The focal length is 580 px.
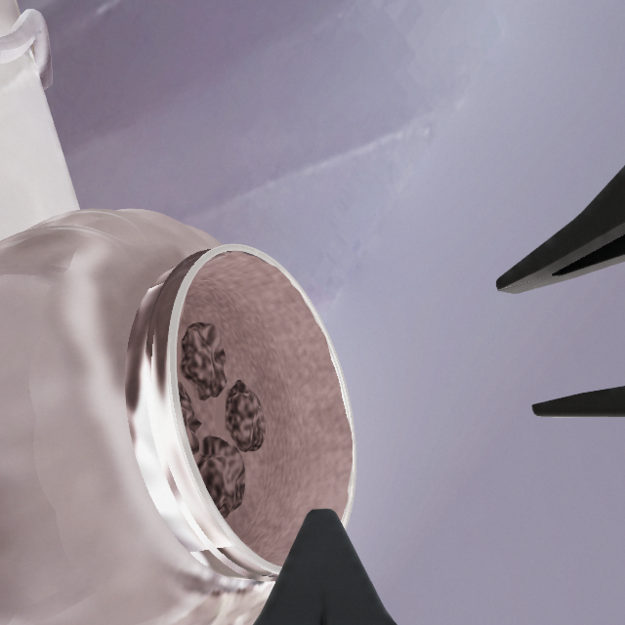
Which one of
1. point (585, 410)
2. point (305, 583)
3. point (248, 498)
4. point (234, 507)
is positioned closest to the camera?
point (305, 583)

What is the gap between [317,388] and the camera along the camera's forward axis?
23.2 cm

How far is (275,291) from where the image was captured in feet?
0.715

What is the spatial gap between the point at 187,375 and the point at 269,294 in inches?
1.83

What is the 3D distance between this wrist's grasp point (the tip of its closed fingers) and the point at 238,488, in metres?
0.093

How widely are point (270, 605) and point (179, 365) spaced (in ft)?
0.417

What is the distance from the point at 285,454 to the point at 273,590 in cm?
15.7

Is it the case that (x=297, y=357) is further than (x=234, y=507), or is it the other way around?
(x=297, y=357)

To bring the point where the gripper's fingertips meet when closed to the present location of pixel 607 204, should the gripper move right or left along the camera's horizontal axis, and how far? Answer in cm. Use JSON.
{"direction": "right", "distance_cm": 7.0}

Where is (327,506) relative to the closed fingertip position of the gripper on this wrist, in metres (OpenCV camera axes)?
(0.004, 0.028, 0.101)

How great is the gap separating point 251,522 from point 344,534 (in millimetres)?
128

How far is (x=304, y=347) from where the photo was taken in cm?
23.0

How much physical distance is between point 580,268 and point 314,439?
115 mm

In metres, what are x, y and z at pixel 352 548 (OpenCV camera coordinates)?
(0.006, 0.035, 0.086)

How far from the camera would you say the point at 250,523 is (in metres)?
0.209

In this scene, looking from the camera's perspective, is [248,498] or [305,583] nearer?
[305,583]

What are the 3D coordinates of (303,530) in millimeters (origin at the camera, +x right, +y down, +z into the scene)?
(-1, 35, 92)

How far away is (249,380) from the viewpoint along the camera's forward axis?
0.237 metres

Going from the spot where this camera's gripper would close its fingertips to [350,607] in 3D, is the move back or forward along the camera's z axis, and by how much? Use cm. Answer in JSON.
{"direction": "back", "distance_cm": 3.5}

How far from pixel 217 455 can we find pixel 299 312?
6.4 centimetres

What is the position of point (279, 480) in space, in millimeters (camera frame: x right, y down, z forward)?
(-13, 65, 223)

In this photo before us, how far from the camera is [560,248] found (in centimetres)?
15.3

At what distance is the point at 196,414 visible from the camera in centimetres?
20.2

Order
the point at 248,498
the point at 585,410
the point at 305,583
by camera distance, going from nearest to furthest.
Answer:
the point at 305,583 → the point at 585,410 → the point at 248,498

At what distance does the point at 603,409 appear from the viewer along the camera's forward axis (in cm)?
14.5

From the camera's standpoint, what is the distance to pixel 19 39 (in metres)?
0.308
